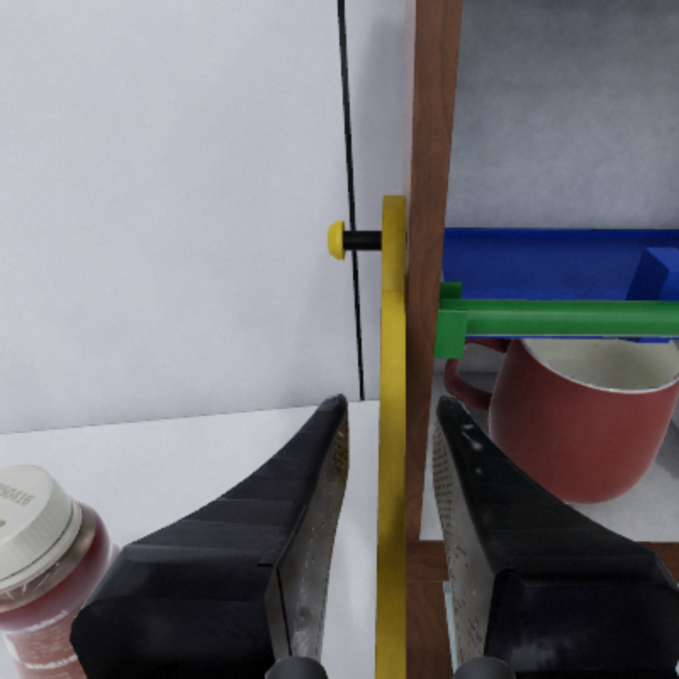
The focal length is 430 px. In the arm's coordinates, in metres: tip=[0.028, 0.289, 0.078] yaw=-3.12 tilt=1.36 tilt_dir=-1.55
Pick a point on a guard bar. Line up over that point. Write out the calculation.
Guard bar: pixel (645, 323)
Spot straight below the gripper: (391, 441)
Gap right in the picture ≈ 0.087 m
Gap up in the picture ≈ 0.036 m
Picture right, in the arm's axes = (cos(yaw), sin(yaw)) = (cos(-3.12), sin(-3.12)) = (-1.000, -0.022)
Picture up, in the arm's axes = (-sin(yaw), cos(yaw)) = (0.022, -1.000)
Move = gap right × picture right + gap up × picture up = 0.087 × (-1.000, -0.022) + 0.036 × (0.022, -1.000) = (-0.086, -0.038) m
Target = tip + move = (0.028, 0.289) + (-0.086, -0.038) = (-0.058, 0.251) m
Distance to move = √((-0.086)² + (-0.038)²) = 0.094 m
Lined up already (within 0.02 m)? 0.094 ≥ 0.02, so no
